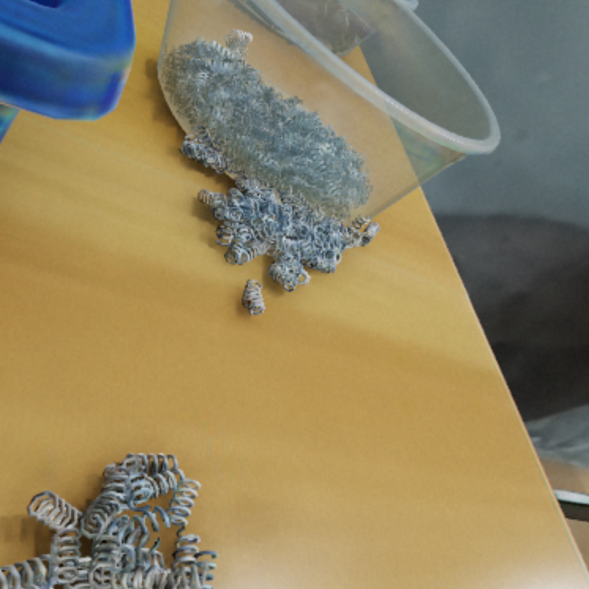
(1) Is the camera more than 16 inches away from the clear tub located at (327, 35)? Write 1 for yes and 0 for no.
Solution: 0
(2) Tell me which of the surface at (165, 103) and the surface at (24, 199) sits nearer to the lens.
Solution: surface at (24, 199)
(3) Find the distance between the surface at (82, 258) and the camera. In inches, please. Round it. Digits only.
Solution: 6
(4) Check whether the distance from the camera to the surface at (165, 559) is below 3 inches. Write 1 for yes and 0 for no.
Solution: 0
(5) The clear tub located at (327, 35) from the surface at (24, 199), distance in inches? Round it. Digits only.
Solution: 7
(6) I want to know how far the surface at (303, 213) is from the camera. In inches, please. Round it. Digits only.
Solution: 8
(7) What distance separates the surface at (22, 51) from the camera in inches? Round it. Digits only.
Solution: 3
